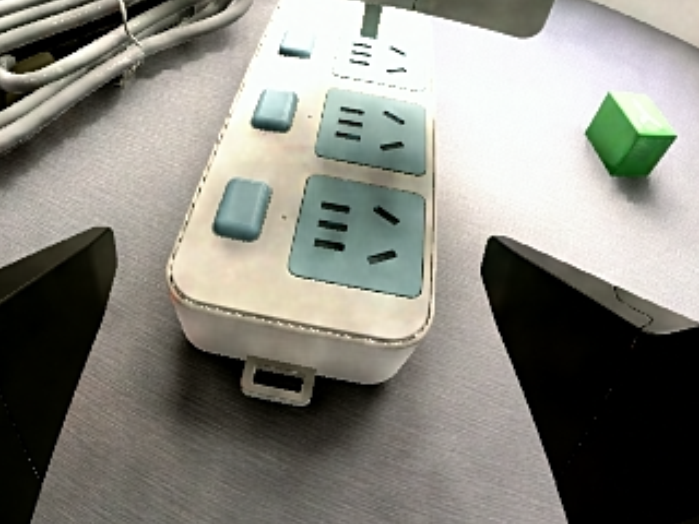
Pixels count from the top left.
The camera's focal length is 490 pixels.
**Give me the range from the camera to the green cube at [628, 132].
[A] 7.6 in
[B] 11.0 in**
[A] 7.6 in

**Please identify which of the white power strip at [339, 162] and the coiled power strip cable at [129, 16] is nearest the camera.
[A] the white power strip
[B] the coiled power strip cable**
[A] the white power strip

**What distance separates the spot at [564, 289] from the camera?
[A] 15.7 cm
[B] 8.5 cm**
[B] 8.5 cm

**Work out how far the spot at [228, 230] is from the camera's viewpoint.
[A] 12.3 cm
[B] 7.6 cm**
[A] 12.3 cm

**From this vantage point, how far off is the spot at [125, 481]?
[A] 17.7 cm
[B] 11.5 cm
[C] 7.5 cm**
[B] 11.5 cm

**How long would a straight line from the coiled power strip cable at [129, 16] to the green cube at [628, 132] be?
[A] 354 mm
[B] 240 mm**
[B] 240 mm

